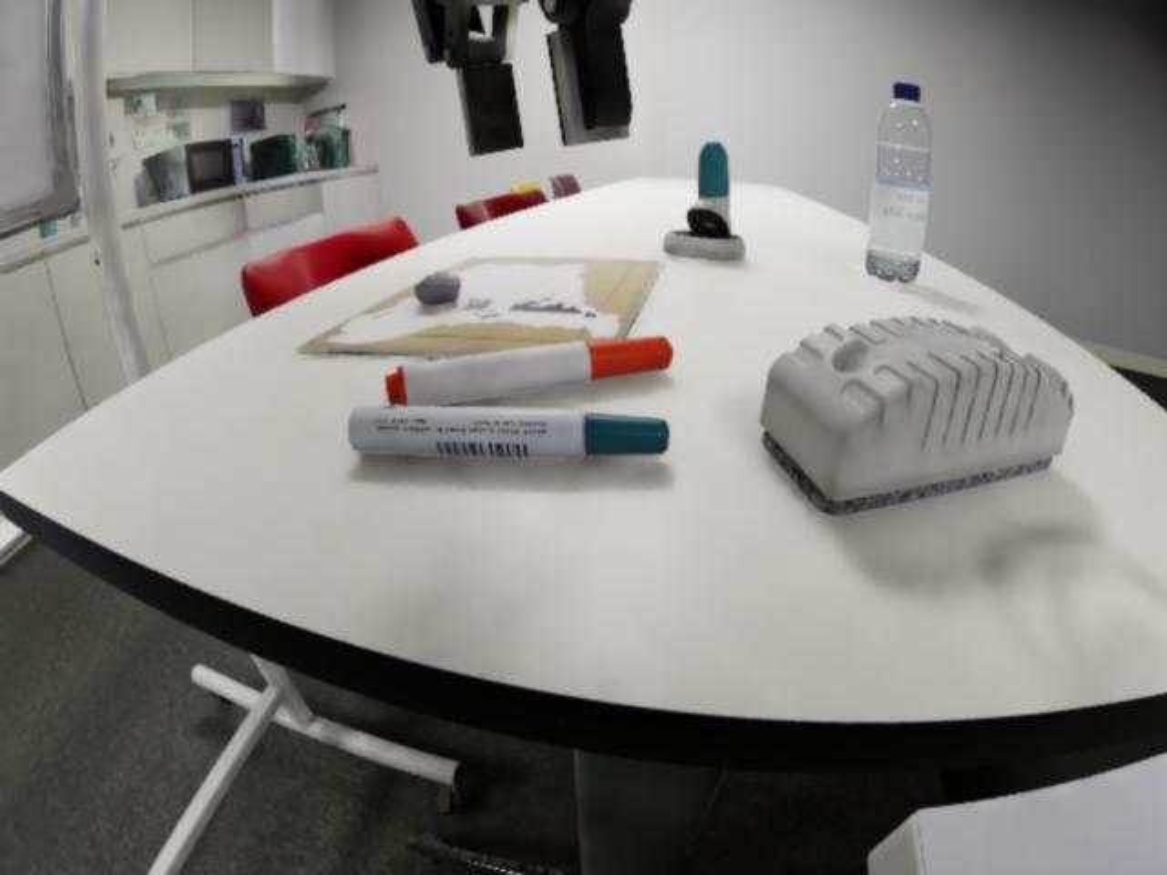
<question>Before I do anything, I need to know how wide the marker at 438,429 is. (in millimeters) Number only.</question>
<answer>18</answer>
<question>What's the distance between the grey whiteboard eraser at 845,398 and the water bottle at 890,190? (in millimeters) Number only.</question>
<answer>439</answer>
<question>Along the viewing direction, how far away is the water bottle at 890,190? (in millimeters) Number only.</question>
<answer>452</answer>
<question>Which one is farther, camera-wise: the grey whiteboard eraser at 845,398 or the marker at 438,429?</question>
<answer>marker</answer>
